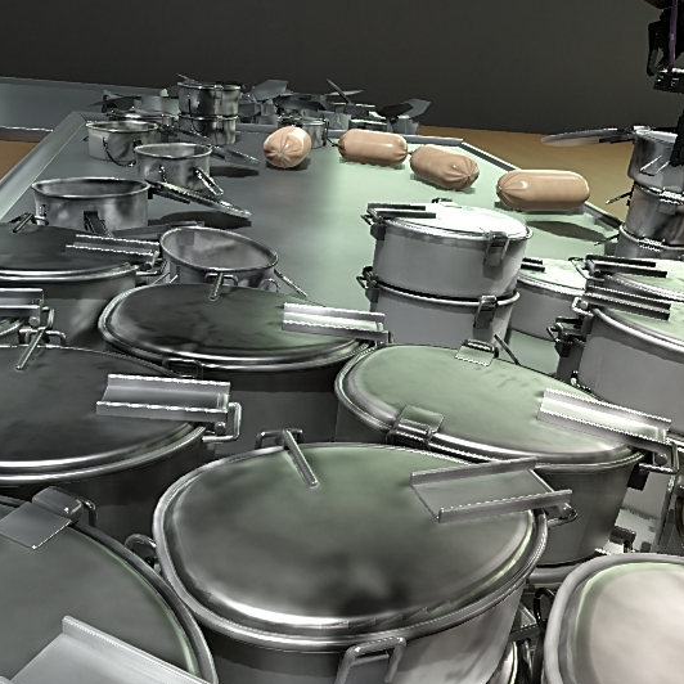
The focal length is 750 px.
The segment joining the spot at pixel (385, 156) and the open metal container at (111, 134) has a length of 60.8 centimetres.
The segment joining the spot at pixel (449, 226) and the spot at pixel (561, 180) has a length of 80.5 centimetres.
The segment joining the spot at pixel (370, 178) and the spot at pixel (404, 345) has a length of 122.8 centimetres.
